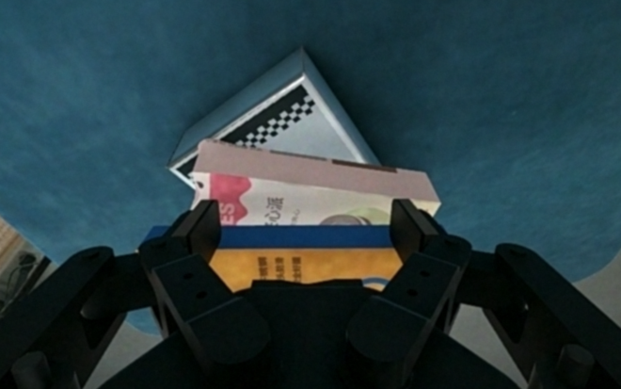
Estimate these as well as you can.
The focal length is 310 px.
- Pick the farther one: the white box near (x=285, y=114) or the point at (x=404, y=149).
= point at (x=404, y=149)
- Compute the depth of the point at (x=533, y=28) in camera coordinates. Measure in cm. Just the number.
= 21
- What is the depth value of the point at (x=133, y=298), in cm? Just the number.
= 10
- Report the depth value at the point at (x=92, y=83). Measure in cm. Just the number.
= 23
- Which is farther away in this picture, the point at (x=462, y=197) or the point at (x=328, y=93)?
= point at (x=462, y=197)
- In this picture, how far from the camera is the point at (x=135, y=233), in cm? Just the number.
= 34
